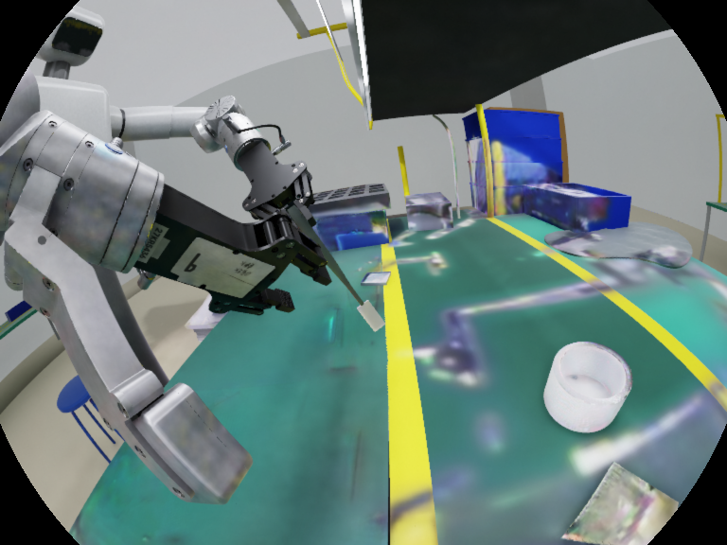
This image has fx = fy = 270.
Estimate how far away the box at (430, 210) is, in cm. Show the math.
Actual size ≈ 16.0 cm
Opposite edges: (407, 213), (452, 209)
Apparent size = √((452 − 407)² + (213 − 209)²) = 45 px
Depth = focal length × actual size ÷ apparent size = 270 × 16.0 ÷ 45 = 96.0 cm
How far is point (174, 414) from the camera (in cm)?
6.3
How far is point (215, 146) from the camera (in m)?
0.362
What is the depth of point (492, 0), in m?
0.177
